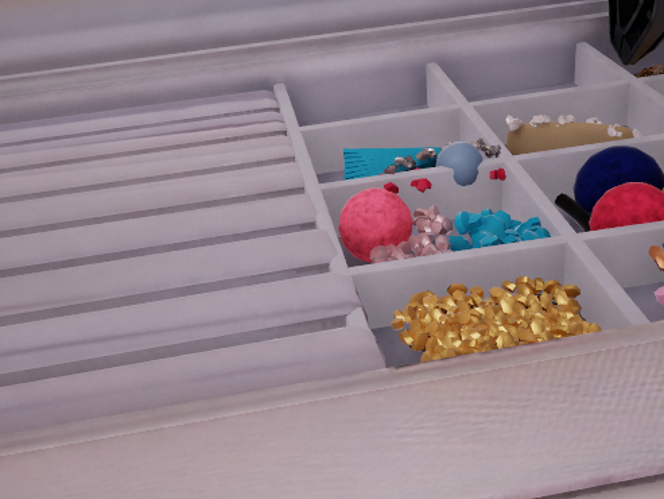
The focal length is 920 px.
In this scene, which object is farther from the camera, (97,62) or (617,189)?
(97,62)

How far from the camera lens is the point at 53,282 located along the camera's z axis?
0.661ft

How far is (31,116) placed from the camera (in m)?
0.305

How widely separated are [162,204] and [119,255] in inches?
1.01

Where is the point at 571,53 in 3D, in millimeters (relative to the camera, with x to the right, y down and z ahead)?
(86, -71, 331)

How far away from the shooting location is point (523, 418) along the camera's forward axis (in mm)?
155

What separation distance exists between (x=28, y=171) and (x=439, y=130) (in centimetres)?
12.2

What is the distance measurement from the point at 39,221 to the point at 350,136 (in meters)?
0.096

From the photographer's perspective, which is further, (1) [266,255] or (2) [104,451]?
(1) [266,255]

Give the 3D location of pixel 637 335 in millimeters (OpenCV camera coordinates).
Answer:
(51, 14, 153)

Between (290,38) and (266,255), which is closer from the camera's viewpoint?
(266,255)

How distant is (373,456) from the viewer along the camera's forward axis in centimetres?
15.3

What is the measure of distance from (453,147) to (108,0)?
0.142 m

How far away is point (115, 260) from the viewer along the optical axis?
20.9cm

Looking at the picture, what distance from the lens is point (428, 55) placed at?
32.1 cm

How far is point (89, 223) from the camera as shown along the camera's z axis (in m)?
0.233

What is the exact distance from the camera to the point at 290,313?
0.182 metres
